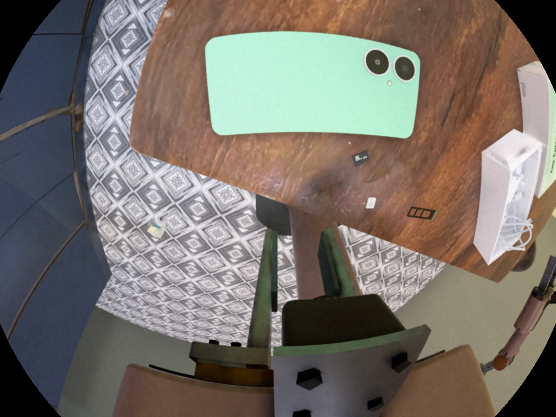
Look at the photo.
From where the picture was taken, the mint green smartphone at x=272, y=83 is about 5.0 in away.
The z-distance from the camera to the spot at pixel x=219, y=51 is 4.4 in.
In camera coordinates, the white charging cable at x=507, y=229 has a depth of 7.7 in.
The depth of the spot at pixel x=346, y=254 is 22.9 in.
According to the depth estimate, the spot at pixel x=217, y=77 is 4.9 in from the camera.
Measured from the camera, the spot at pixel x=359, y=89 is 5.1 in away.
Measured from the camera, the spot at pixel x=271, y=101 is 5.3 in away.
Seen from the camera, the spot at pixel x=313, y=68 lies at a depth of 4.8 in.
